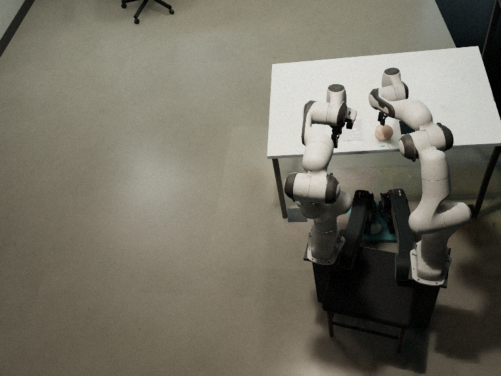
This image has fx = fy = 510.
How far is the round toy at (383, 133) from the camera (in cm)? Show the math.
Real span ≈ 9.9 cm
Edge pixels: (374, 133), (393, 133)
Apparent span = 393 - 374 = 19 px
Distance from the camera = focal length * real span / apparent span = 510 * 9.9 / 19 = 265.7 cm
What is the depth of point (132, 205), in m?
3.772
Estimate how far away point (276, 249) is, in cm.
335.2
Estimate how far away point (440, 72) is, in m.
3.027
